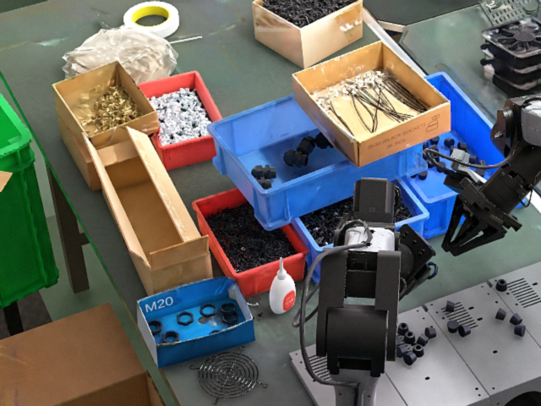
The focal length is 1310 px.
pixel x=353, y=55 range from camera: 2.19 meters.
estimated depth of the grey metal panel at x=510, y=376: 1.92 meters.
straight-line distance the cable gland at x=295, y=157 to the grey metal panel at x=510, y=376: 0.51 meters.
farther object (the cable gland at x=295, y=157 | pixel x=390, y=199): The cable gland at x=295, y=157.
